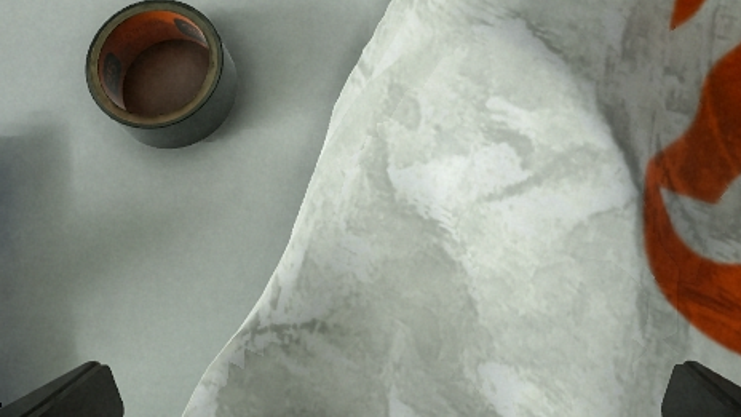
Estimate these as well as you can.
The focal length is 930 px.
How far laterally do the gripper fingers have to travel to be aligned with pixel x=513, y=168?
1: left 30 mm 2: right 30 mm
2
How far must the jaws travel forward to reach the level of pixel x=622, y=119?
1: 335 mm 2: 577 mm 3: 113 mm 4: 194 mm
3
Compute the distance along the gripper's forward axis from the finger tips to pixel x=513, y=168.
1: 41 mm 2: 66 mm 3: 175 mm 4: 108 mm
4
Looking at the image, how far left or right of the fingertips is pixel x=622, y=119?
1: right 58 mm 2: left 58 mm
1
